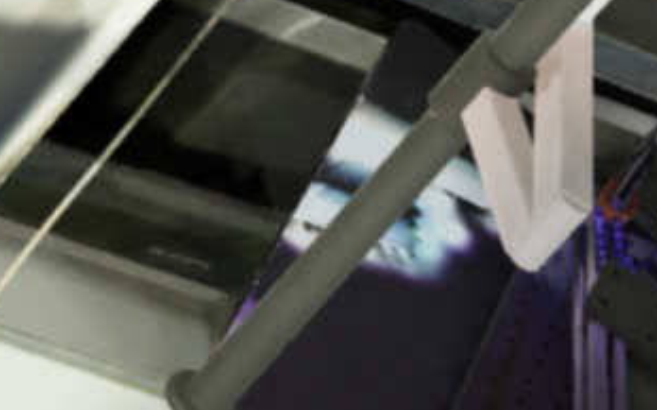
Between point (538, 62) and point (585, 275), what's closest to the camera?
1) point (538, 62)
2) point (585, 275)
1) point (538, 62)
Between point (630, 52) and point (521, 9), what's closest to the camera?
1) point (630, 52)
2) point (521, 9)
2) point (521, 9)
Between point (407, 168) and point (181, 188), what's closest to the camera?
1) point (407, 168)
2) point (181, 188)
1) point (407, 168)
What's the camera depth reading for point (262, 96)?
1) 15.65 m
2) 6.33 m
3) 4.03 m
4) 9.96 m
3) 4.03 m
